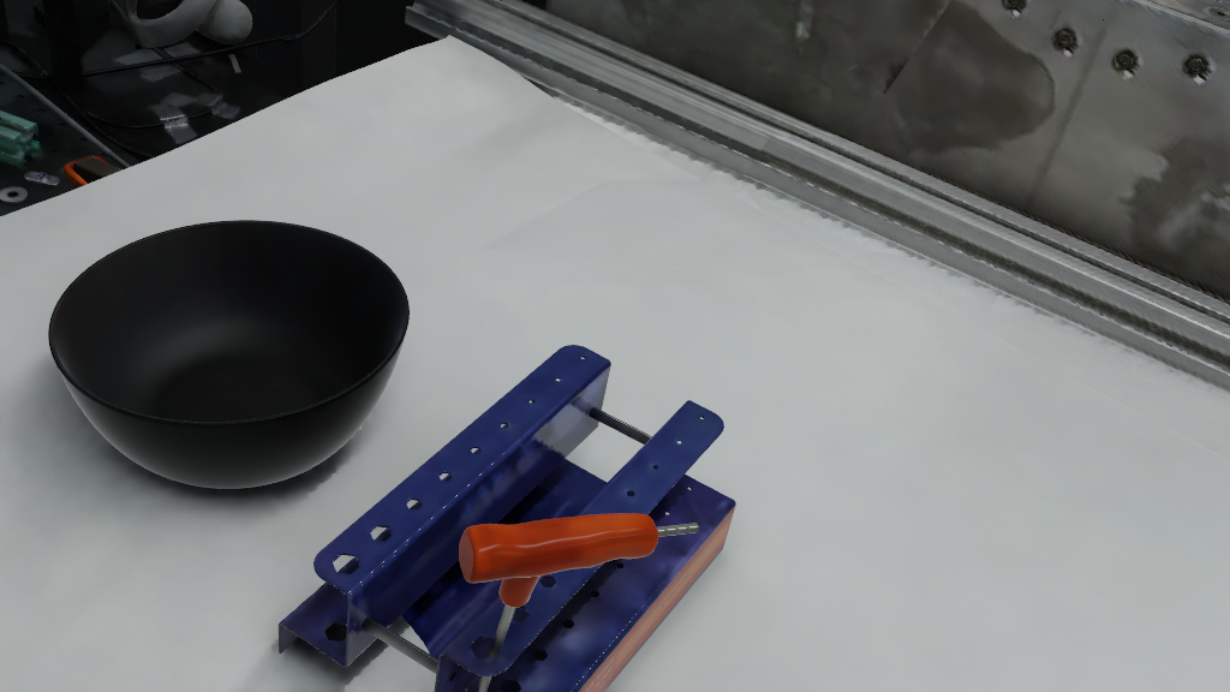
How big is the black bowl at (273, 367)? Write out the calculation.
Real size ≈ 16.5 cm
Edges: (51, 354), (399, 354)
Size in the image = 399 - 51 = 348 px
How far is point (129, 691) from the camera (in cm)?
57.0
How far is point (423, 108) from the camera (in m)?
0.948
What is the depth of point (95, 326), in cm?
68.8
